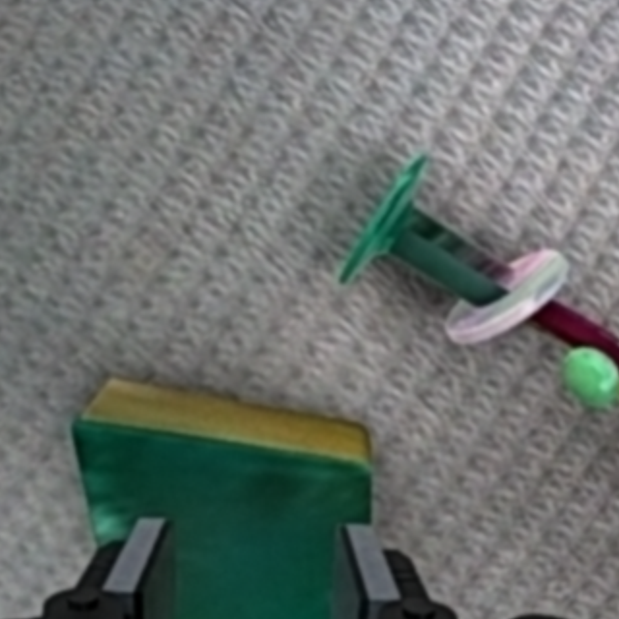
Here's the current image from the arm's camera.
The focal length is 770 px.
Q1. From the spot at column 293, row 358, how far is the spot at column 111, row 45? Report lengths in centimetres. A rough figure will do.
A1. 10 cm

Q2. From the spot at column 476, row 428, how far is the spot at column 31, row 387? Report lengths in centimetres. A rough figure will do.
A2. 13 cm

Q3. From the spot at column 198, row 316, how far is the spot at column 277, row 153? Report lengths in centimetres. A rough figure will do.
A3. 5 cm

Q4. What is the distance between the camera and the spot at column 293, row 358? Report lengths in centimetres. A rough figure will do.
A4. 21 cm

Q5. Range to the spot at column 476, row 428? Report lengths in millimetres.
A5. 219 mm

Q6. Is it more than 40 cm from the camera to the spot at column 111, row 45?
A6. no

